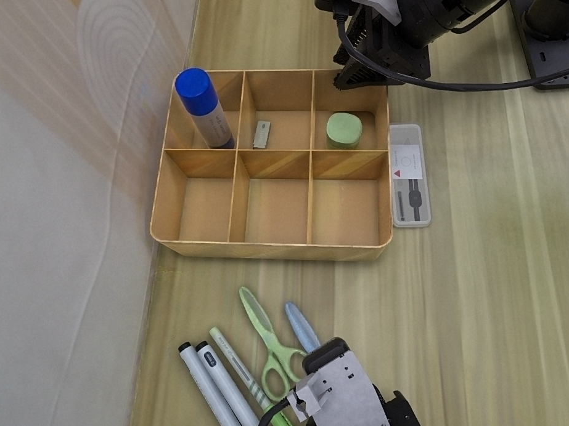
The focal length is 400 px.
(1) Tell me the distance between the camera and the black white marker at (x=207, y=351). Tell me briefly.
Solution: 43.5 centimeters.
(2) Of the surface at (x=230, y=120) and the green highlighter pen at (x=262, y=397), which is a longer way from the camera? Answer in a sentence.
Solution: I think the surface at (x=230, y=120).
(3) how much farther is the surface at (x=235, y=28) compared to the glue bottle at (x=215, y=121)
Tell me briefly.
Solution: By about 15.3 centimeters.
(4) Camera distance of the blue scissors at (x=293, y=313)? Tell me briefly.
Solution: Somewhere near 45.0 centimeters.
